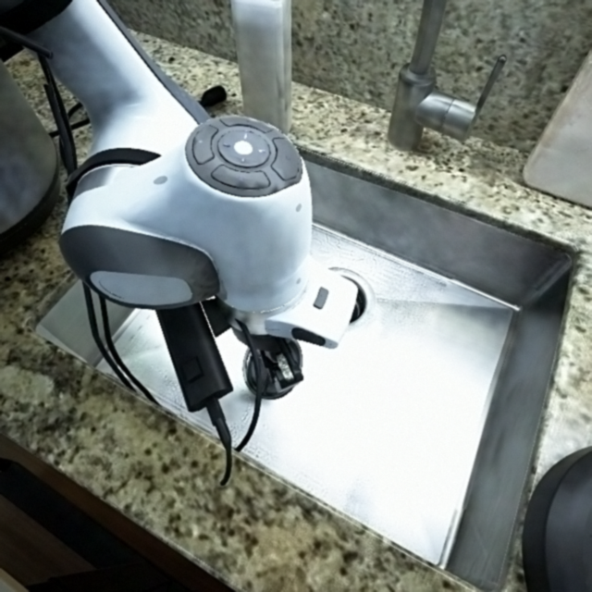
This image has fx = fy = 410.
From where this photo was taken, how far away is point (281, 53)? 48.6 cm
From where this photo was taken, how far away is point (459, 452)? 52.2 cm
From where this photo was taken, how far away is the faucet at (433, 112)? 50.8 cm
